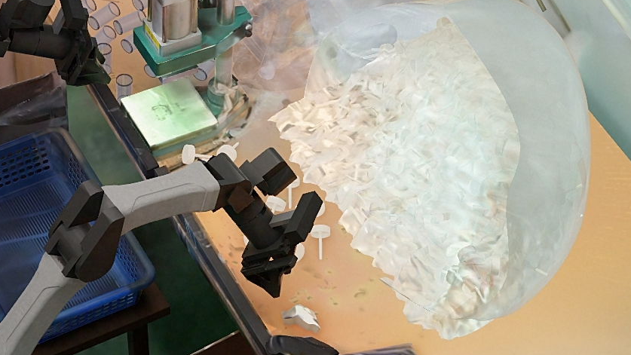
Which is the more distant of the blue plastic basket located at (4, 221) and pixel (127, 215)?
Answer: Measured from the camera, the farther of the blue plastic basket located at (4, 221) and pixel (127, 215) is the blue plastic basket located at (4, 221).
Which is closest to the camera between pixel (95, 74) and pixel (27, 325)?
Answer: In the depth comparison of pixel (95, 74) and pixel (27, 325), the closer one is pixel (27, 325).
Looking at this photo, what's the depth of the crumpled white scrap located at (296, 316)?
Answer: Looking through the camera, the crumpled white scrap located at (296, 316) is about 3.52 metres away.
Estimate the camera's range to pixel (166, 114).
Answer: From the viewpoint of this photo, pixel (166, 114) is 3.77 metres away.
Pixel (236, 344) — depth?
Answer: The image puts pixel (236, 344) at a depth of 3.64 metres.
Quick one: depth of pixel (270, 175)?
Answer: In camera coordinates, pixel (270, 175) has a depth of 3.35 metres.
